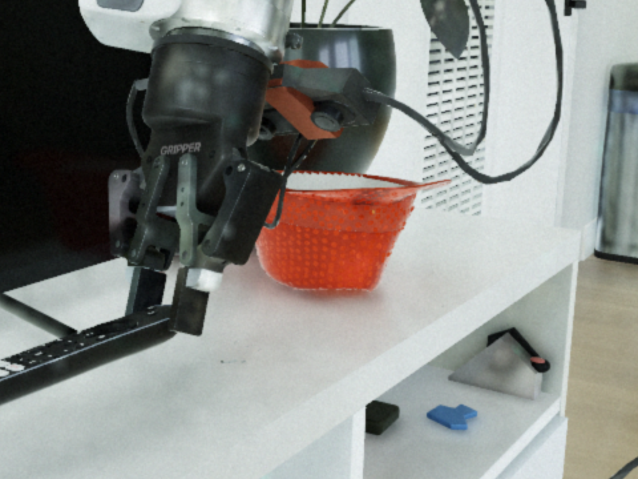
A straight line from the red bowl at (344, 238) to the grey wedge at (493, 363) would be 43.6 cm long.
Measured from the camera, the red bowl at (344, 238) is 87.0 cm away.
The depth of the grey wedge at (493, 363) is 123.2 cm.
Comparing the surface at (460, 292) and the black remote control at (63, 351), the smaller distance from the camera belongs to the black remote control at (63, 351).
